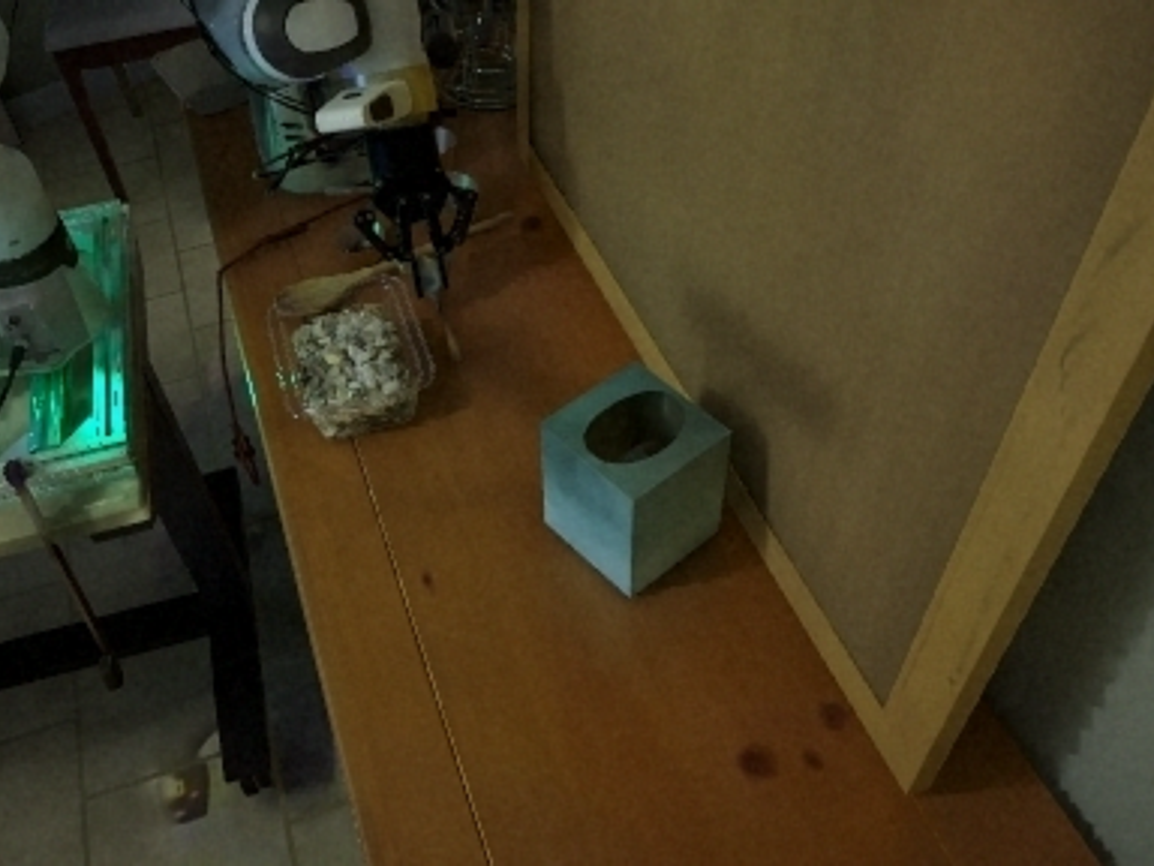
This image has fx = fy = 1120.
Q1. Which of these is closer to the viewer: the light blue tissue box or the clear plastic container?
A1. light blue tissue box

Q2. Before the grasp: does the clear plastic container fit within a 10 in grip aperture?
A2. yes

